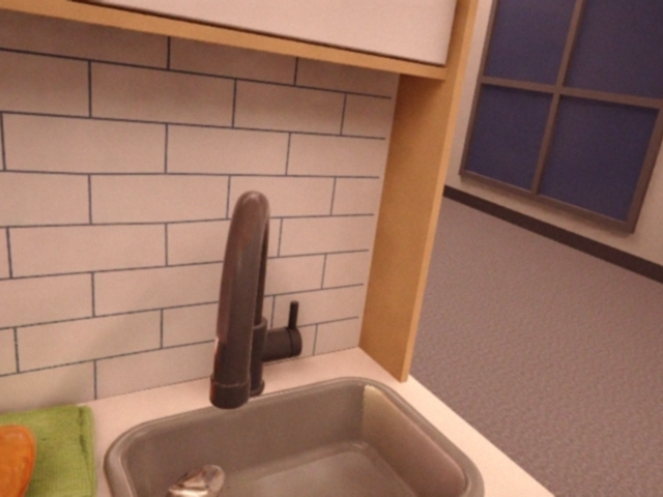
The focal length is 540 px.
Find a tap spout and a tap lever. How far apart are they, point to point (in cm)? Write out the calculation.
Tap spout: pixel (238, 300), depth ≈ 31.7 cm
Tap lever: pixel (298, 341), depth ≈ 48.1 cm
Offset across the image ≈ 5.3 cm
Depth offset = 48.1 - 31.7 = 16.4 cm
Total distance = √(offset across the image² + depth offset²) = √(5.3² + 16.4²) = 17.2 cm
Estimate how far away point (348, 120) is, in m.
0.480
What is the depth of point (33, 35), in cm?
33.3
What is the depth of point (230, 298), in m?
0.317
